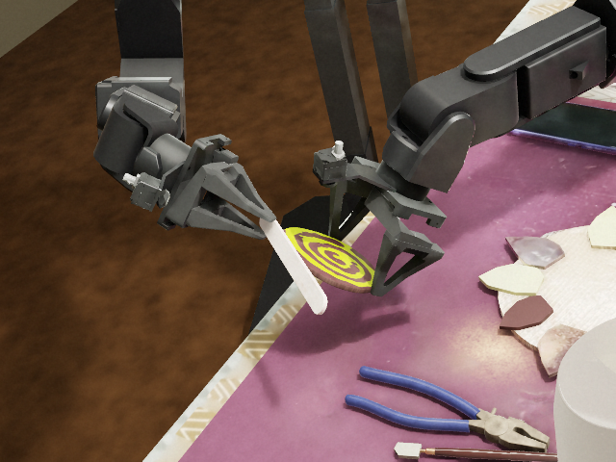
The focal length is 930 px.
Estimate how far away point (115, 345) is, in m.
2.187
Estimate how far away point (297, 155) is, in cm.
263.0
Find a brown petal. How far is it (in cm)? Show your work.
Location: (519, 318)
Edge pixels: (502, 318), (550, 306)
Size in pixels = √((550 − 502)² + (318 − 306)²) = 49 px
True size ≈ 5.1 cm
Depth = focal length × true size ÷ size in pixels = 930 × 5.1 ÷ 49 = 96.8 cm
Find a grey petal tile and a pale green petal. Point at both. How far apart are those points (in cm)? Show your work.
Grey petal tile: at (541, 249), depth ≈ 102.7 cm
Pale green petal: at (531, 280), depth ≈ 99.4 cm
Gap across the image ≈ 3.7 cm
Depth gap = 102.7 − 99.4 = 3.3 cm
Straight-line distance = √(gap across the image² + depth gap²) = √(3.7² + 3.3²) = 5.0 cm
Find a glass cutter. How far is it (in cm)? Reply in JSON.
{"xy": [406, 452], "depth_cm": 86.6}
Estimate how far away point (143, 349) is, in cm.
215.4
